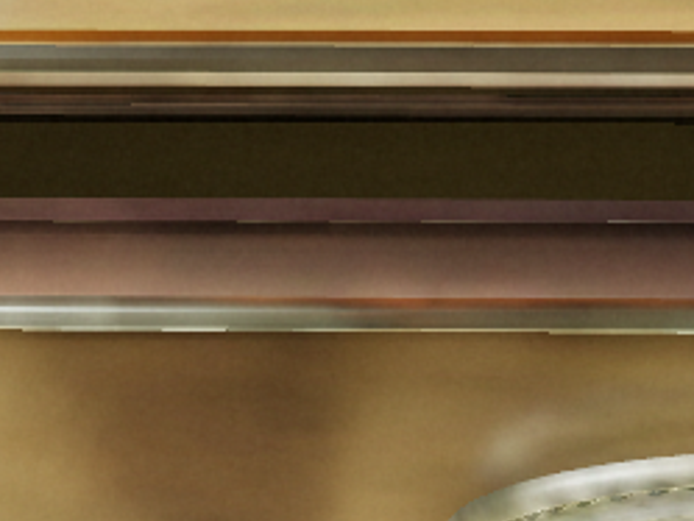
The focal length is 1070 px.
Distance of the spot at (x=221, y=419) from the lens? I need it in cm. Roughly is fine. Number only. 13
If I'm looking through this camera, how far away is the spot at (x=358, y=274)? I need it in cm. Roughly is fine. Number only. 11
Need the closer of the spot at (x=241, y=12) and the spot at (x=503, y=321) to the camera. spot at (x=241, y=12)
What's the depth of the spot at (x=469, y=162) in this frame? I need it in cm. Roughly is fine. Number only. 10
